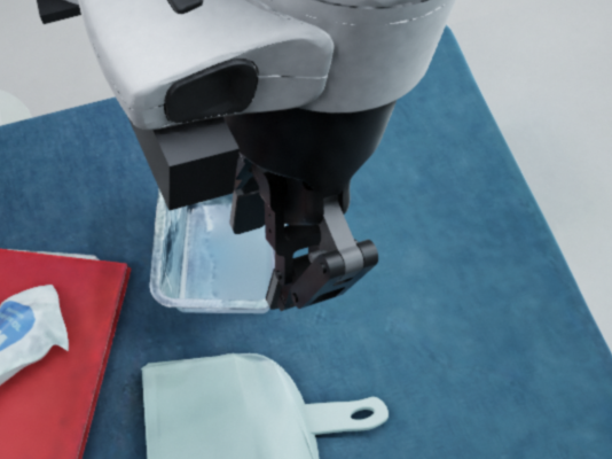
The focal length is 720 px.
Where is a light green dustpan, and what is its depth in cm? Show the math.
Pixel: (232, 399)
Edge pixels: (146, 440), (388, 412)
Apparent span = √((388 - 146)² + (440 - 412)²) = 244 px
Physical span ≈ 20.2 cm
Depth = focal length × physical span / apparent span = 720 × 20.2 / 244 = 59.6 cm
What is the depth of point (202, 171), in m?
0.245
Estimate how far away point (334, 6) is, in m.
0.215
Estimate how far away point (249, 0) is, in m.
0.226
